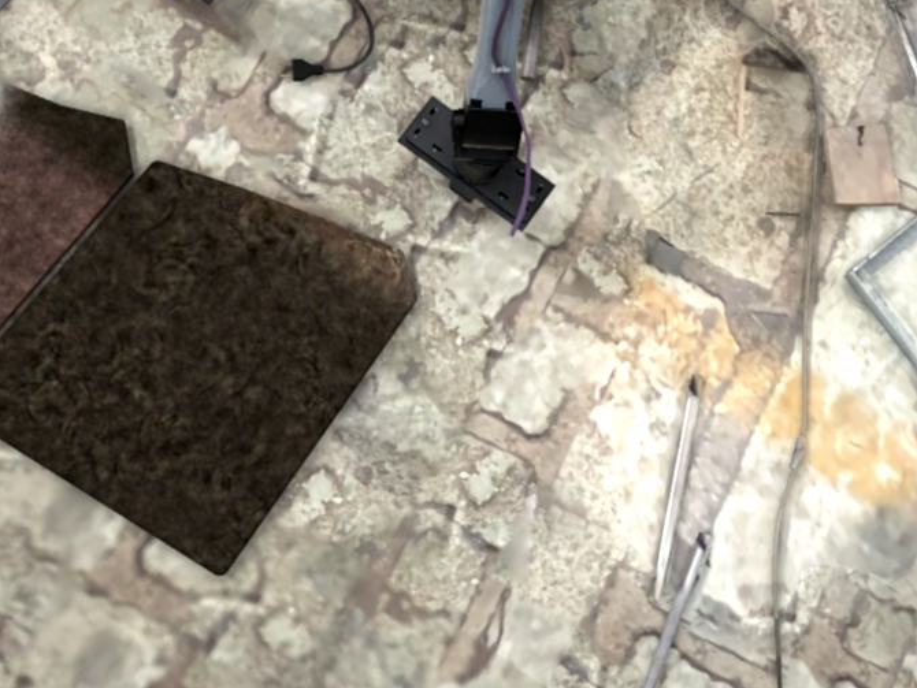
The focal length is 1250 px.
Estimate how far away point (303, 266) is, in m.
1.725
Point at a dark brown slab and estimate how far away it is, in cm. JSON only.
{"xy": [196, 391], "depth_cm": 165.6}
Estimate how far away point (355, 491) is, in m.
1.693
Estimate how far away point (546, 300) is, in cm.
181.4
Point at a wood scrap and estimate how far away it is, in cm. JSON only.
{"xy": [871, 179], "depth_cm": 195.6}
